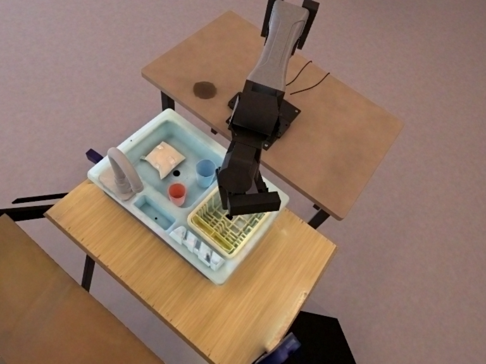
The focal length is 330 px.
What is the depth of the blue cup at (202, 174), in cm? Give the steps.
Real span ≈ 7.3 cm
Opposite edges: (199, 186), (208, 159)
Span in the image = √((208 − 199)² + (186 − 159)²) = 28 px
Distance = focal length × real span ÷ span in the image = 330 × 7.3 ÷ 28 = 86.0 cm
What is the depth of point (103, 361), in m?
0.572
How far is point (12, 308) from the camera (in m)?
0.587
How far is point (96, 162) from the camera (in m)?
0.797
